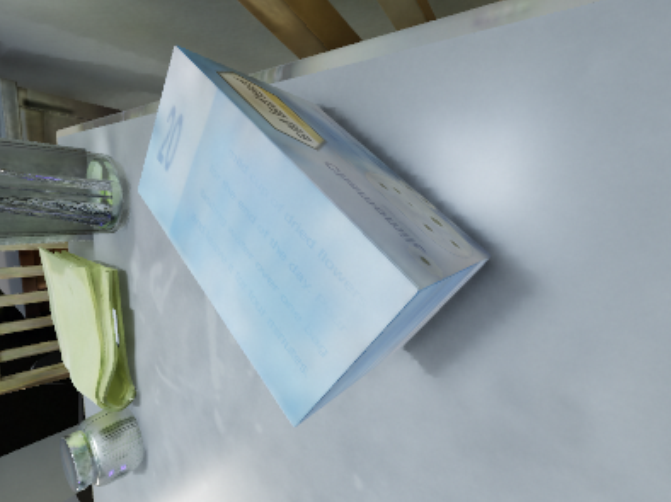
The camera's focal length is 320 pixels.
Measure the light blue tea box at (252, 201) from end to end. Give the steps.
Actual size ~ 13.2 cm
Opposite edges: (158, 107), (399, 348)
Size in pixels = sqrt((399 - 158)**2 + (348 - 107)**2) = 341 px
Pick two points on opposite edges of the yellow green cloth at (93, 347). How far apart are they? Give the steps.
Actual size ~ 20.2 cm
Opposite edges: (77, 255), (105, 409)
Size in pixels = sqrt((105 - 77)**2 + (409 - 255)**2) = 157 px
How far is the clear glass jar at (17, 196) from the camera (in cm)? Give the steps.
Actual size ~ 8.0 cm
Opposite edges: (17, 142), (17, 236)
Size in pixels = 236 - 142 = 94 px
Distance from the camera = focal length * actual size / size in pixels = 320 * 8.0 / 94 = 27.2 cm
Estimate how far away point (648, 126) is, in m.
0.11
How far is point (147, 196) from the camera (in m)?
0.14
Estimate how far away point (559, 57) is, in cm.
11.8
